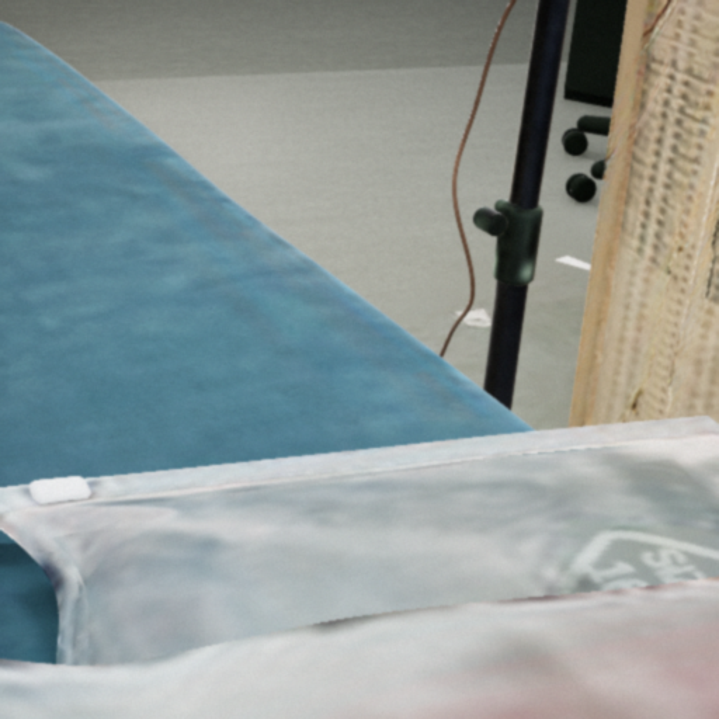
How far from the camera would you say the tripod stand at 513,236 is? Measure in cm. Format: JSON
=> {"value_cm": 95.8}
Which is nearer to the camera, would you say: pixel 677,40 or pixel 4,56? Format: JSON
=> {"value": "pixel 4,56"}
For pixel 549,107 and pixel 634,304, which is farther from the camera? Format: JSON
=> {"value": "pixel 634,304"}
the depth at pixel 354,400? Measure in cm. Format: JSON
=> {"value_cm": 40.0}
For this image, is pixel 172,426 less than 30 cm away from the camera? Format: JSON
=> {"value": false}
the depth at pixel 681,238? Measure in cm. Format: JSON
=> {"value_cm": 127.7}
